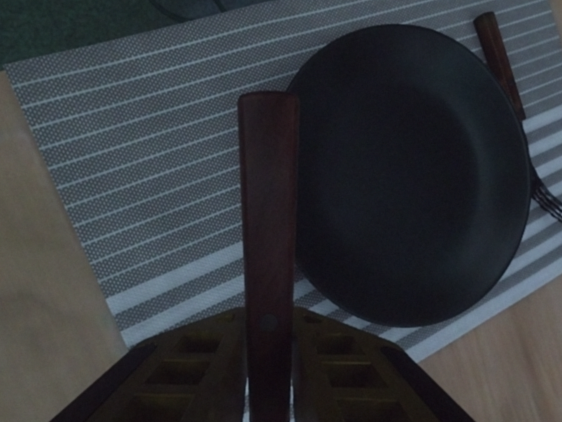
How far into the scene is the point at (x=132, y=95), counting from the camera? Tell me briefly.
It's about 15.8 cm away.
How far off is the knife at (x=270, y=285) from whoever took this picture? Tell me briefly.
The knife at (x=270, y=285) sits about 6.7 cm away.
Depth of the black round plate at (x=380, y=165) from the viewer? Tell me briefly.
Around 18.9 cm.
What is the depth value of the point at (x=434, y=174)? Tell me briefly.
Somewhere near 20.0 cm.
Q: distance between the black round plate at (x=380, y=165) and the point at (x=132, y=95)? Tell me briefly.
Around 18.0 cm.
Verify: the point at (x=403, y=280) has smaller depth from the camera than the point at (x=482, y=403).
Yes.
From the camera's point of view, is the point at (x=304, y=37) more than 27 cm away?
No.
